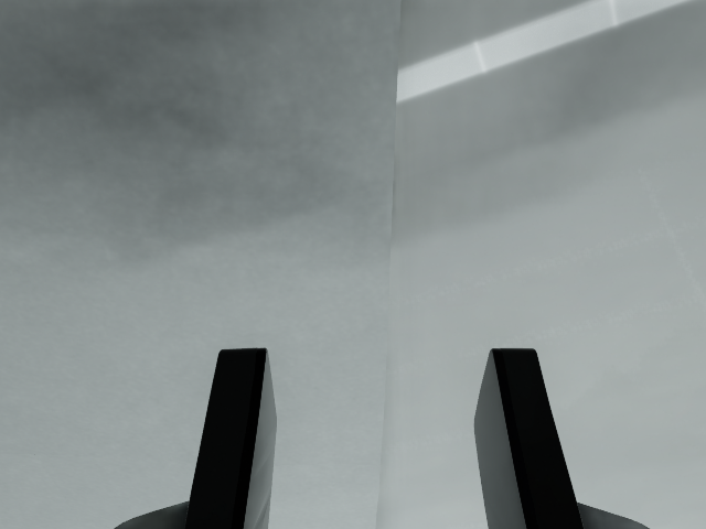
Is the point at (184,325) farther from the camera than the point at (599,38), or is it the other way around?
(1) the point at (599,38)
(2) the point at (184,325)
(2)
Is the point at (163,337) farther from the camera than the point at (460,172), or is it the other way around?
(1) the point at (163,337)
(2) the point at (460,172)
(1)
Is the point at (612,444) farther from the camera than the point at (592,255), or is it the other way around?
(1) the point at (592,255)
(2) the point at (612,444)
(2)
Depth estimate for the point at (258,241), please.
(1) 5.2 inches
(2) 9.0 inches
(1)
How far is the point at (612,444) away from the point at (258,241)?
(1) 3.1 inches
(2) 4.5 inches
(2)
